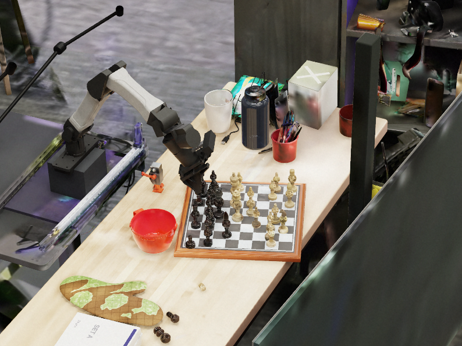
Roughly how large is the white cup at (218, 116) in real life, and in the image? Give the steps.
Actual span ≈ 14.6 cm
Edges: (218, 89), (218, 133)
Apparent span = 133 - 89 = 44 px
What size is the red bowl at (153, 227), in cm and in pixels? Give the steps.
Actual span ≈ 14.5 cm
Edges: (144, 252), (158, 208)
Apparent span = sqrt((158 - 144)^2 + (252 - 208)^2) = 46 px
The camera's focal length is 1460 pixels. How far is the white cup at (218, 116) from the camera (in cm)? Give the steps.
Distance from the camera = focal length * actual span / apparent span = 1460 * 14.6 / 44 = 484.5 cm
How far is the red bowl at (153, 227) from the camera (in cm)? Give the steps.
Distance from the camera = focal length * actual span / apparent span = 1460 * 14.5 / 46 = 460.2 cm
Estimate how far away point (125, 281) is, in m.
4.279
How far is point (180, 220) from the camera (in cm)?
449.7
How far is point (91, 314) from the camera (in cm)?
417.0
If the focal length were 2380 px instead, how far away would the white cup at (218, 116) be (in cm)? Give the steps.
Distance from the camera = focal length * actual span / apparent span = 2380 * 14.6 / 44 = 789.7 cm
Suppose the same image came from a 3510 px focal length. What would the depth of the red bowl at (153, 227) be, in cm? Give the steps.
Distance from the camera = focal length * actual span / apparent span = 3510 * 14.5 / 46 = 1106.4 cm
